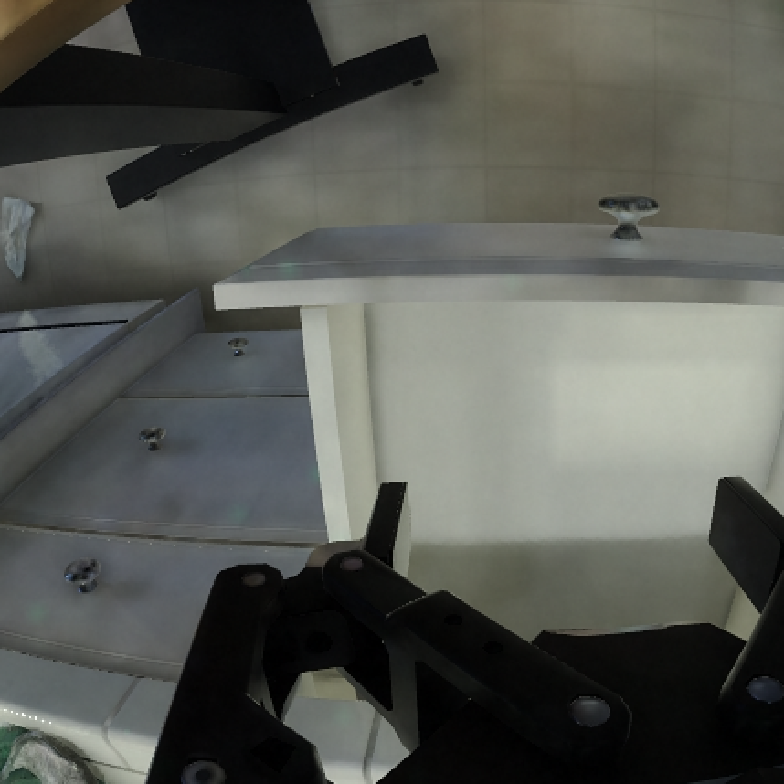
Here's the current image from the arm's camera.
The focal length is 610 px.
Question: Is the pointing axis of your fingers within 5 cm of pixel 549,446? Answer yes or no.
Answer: No.

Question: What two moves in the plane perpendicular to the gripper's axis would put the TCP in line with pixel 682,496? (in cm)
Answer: 13.3 to the right, 11.1 down

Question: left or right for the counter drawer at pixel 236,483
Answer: left

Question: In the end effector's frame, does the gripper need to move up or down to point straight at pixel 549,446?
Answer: down

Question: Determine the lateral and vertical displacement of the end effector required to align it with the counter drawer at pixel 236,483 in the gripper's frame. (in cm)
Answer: 23.6 to the left, 16.2 down

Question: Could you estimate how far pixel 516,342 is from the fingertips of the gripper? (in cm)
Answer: 20.4

